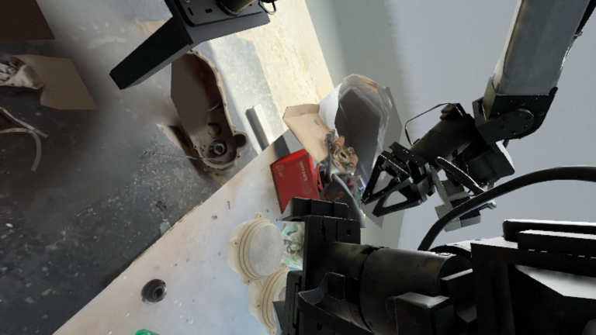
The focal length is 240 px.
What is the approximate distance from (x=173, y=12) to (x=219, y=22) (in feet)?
0.251

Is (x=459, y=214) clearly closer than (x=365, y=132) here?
Yes

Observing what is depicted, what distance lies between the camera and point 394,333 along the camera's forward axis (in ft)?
0.440

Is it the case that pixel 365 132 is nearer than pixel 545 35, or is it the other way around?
pixel 545 35

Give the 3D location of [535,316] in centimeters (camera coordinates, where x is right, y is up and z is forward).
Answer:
(8.4, -5.2, 8.5)

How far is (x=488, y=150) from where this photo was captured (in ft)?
1.202

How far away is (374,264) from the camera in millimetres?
155

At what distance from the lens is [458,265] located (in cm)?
13.5

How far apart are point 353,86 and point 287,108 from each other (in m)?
0.196

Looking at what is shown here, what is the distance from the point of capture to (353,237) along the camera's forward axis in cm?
23.4

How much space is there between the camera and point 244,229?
0.372 m

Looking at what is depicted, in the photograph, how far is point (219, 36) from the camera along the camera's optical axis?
400 millimetres

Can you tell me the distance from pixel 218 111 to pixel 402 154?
629 millimetres

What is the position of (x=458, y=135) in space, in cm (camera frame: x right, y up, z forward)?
(24.1, 4.8, 36.2)

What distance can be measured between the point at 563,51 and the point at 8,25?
93.0 cm

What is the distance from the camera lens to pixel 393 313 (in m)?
0.125

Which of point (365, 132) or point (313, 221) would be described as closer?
point (313, 221)
